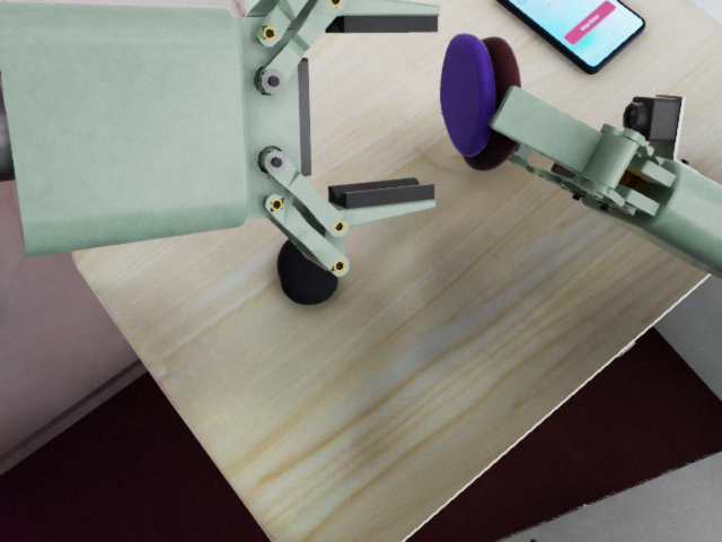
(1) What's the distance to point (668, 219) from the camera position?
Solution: That's 16.3 inches.
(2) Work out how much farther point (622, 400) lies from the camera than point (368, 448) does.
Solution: 25.8 inches.
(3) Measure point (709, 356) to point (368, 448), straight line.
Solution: Best guess: 30.7 inches.
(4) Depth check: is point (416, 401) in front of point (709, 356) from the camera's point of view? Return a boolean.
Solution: true
